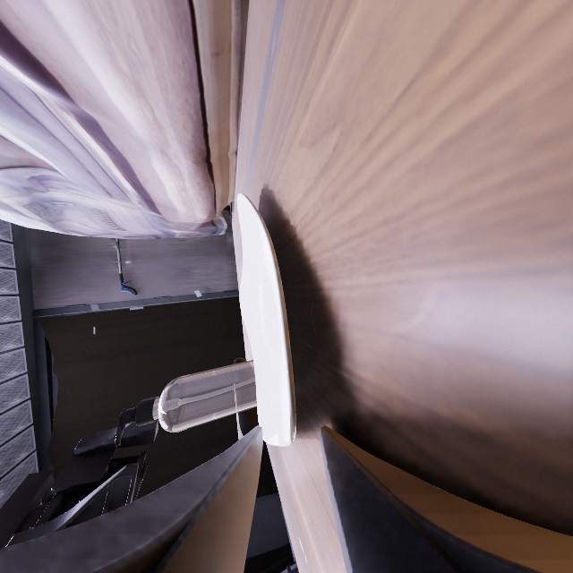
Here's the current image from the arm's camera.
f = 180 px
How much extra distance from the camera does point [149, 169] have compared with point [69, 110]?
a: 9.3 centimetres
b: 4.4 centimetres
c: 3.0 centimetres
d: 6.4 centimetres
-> a: 9.3 centimetres
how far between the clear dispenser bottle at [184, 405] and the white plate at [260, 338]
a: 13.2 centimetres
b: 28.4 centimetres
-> a: 13.2 centimetres
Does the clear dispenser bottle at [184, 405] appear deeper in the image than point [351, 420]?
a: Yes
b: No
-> a: Yes
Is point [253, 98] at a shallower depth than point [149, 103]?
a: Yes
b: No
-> a: Yes
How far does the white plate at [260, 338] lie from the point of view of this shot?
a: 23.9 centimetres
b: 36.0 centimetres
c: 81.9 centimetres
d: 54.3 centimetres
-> a: 23.9 centimetres
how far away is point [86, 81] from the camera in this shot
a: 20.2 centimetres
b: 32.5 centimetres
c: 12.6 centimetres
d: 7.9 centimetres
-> a: 20.2 centimetres
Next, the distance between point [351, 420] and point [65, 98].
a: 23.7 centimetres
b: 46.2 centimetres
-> b: 46.2 centimetres
